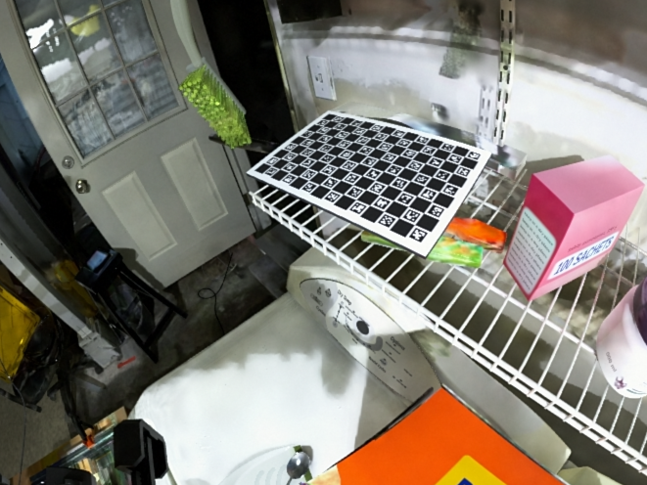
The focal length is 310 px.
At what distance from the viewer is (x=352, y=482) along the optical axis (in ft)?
0.639

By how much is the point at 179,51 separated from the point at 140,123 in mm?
397

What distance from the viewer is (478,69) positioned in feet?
1.335

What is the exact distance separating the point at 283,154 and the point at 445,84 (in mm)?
311

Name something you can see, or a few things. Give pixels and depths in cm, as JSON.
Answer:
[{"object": "white jar", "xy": [619, 333], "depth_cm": 19.0}, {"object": "green brush", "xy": [216, 100], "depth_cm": 35.5}, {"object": "black stool", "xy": [102, 284], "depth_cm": 122.0}, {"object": "pink box", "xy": [589, 226], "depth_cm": 21.8}]

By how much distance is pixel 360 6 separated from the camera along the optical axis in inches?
18.77

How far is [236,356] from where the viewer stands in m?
0.627

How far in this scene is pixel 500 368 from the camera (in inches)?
32.07

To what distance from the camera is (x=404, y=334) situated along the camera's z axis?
1.534 feet

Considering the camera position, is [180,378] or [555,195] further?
[180,378]

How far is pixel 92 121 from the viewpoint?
3.559 feet

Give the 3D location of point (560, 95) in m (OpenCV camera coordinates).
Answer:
(0.347, -0.208, 0.326)

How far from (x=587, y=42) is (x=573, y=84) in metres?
0.069

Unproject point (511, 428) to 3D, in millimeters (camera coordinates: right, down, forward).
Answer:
(279, 275, 346)

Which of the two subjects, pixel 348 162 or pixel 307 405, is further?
pixel 307 405

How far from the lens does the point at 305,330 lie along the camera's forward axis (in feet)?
2.135

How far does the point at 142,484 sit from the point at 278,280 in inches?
69.03

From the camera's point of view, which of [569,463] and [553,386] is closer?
[569,463]
